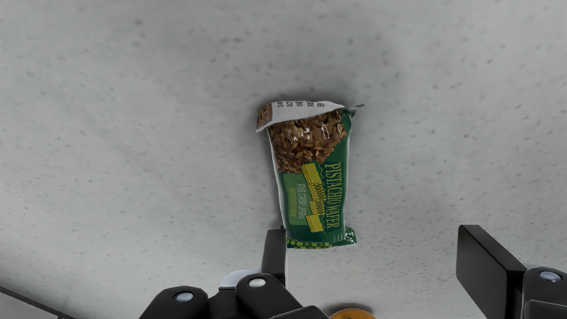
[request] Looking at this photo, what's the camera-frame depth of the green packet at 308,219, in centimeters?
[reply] Roughly 27.2cm from the viewpoint.
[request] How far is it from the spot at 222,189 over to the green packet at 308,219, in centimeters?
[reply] Roughly 5.8cm in a straight line.
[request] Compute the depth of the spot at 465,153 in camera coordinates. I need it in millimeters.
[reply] Estimated at 262mm.
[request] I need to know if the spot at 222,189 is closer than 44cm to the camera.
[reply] Yep
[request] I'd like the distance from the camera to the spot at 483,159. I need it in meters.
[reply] Roughly 0.267m.
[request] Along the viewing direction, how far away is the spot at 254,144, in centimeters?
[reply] It's 25.3cm away.
